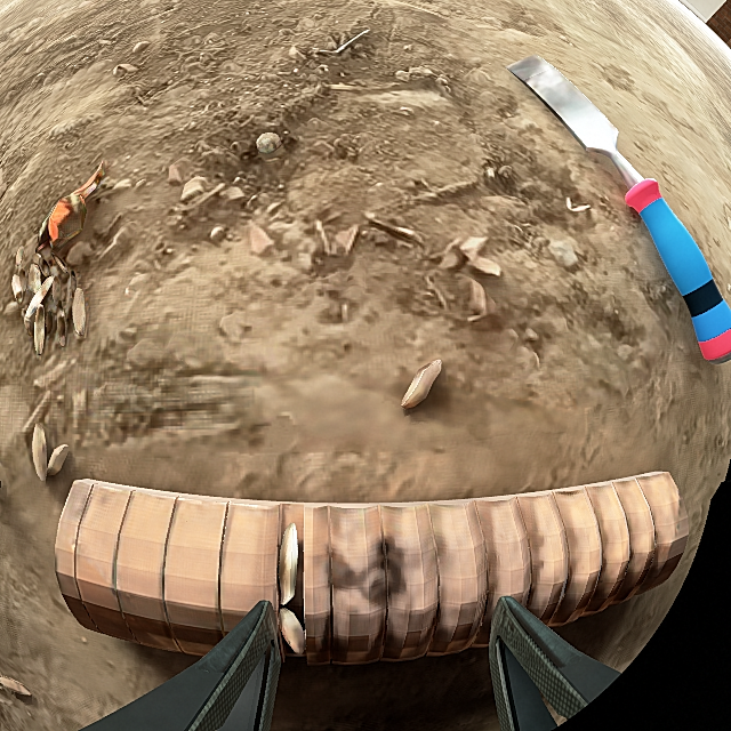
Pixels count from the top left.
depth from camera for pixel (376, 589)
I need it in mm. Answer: Around 115 mm
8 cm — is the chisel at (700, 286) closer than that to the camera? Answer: No
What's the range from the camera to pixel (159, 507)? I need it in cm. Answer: Around 12.0 cm
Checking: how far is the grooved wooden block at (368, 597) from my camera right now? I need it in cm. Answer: Around 11.2 cm
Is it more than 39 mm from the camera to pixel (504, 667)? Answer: Yes
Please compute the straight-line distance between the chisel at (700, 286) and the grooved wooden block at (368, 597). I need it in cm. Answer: Around 25.7 cm
